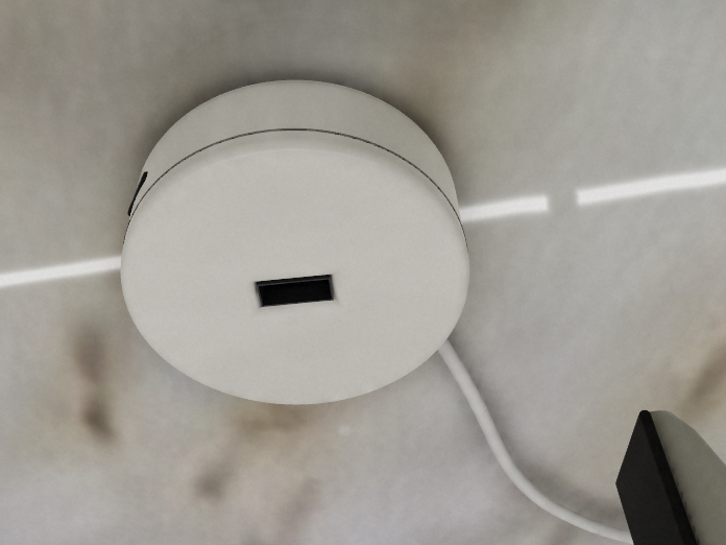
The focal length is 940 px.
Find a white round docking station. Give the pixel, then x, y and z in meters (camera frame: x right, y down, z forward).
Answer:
(239, 235), at (-0.020, -0.006, 0.151)

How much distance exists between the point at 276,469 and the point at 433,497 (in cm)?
4.1

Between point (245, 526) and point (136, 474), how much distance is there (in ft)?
0.113

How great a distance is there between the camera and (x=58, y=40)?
15.1 centimetres

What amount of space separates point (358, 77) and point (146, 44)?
36 mm

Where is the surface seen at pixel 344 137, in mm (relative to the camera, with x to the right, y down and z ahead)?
(-3, -21, 144)

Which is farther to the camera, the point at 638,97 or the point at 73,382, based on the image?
the point at 73,382

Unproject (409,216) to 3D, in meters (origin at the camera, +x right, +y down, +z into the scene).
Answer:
(0.007, -0.009, 0.150)

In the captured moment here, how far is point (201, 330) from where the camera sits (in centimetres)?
16.4

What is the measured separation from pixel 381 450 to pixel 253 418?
0.032 meters

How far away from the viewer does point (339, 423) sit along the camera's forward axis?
0.720 ft

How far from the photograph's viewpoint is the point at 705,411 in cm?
22.2

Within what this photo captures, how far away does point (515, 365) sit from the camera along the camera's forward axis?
0.209 metres

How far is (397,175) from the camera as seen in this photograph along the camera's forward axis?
0.145 meters

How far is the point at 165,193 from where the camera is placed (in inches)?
5.71

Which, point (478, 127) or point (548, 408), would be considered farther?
point (548, 408)

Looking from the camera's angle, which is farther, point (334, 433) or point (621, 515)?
point (621, 515)

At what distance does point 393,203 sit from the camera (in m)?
0.148
